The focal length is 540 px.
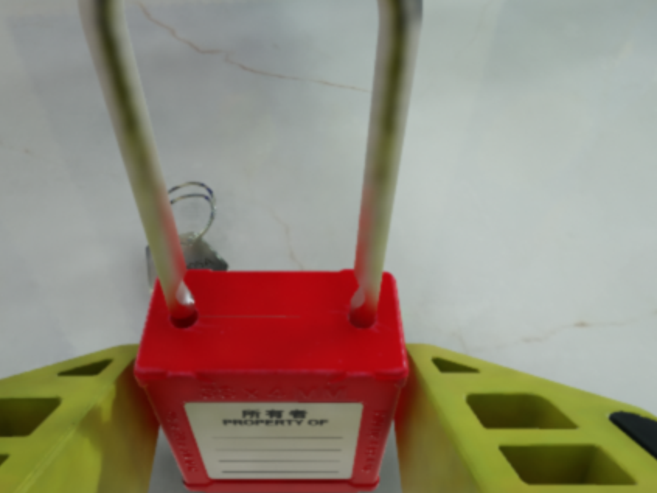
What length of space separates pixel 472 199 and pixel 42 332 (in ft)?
0.453

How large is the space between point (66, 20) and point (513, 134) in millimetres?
217

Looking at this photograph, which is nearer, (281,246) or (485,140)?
(281,246)

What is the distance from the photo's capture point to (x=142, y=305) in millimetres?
149

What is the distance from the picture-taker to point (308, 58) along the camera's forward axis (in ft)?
0.812

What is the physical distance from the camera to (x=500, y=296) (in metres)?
0.157

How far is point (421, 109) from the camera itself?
0.222 metres

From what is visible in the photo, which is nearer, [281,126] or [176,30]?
[281,126]

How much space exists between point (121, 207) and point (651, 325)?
16.2 centimetres

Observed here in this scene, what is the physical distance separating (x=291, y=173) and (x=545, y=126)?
103mm

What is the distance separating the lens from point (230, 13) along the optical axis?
276 millimetres

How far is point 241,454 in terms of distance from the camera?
94 millimetres

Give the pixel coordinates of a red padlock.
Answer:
[274, 360]

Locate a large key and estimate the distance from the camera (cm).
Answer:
(196, 249), 16.0 cm

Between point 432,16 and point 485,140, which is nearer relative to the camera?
point 485,140

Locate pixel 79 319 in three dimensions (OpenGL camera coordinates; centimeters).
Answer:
(-6.8, -2.0, -14.5)

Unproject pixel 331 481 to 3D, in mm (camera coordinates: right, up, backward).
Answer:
(1, -45, -103)

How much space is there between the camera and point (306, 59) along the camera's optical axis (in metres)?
0.246

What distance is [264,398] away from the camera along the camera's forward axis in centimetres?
8.0
